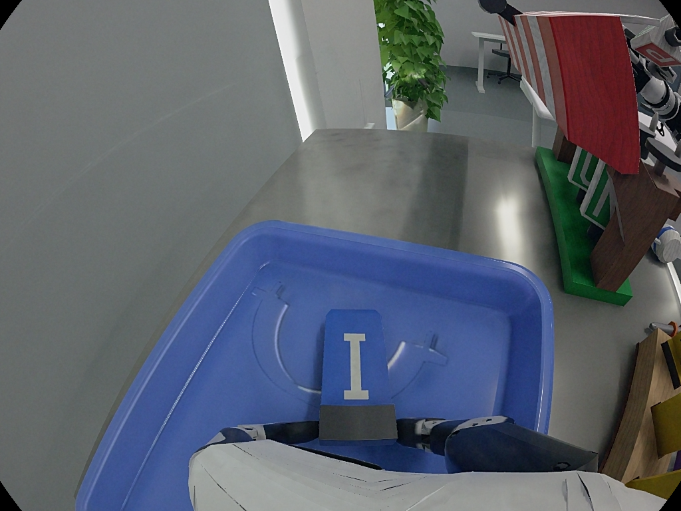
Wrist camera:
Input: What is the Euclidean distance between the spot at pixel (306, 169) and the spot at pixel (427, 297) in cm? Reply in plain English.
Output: Between the spot at pixel (306, 169) and the spot at pixel (427, 297), the distance is 24.2 cm.
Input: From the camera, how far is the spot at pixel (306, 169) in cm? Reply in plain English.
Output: The estimated depth of the spot at pixel (306, 169) from the camera is 36.1 cm.
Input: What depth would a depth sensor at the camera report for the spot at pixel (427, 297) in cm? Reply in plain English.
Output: Measured from the camera, the spot at pixel (427, 297) is 20.2 cm away.
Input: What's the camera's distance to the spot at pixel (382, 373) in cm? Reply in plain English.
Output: The spot at pixel (382, 373) sits 14.3 cm from the camera.
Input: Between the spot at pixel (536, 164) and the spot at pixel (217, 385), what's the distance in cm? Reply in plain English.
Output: The vector from the spot at pixel (536, 164) to the spot at pixel (217, 385) has a length of 43.7 cm.
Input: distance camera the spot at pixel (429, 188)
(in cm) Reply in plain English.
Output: The spot at pixel (429, 188) has a depth from the camera of 29.5 cm.
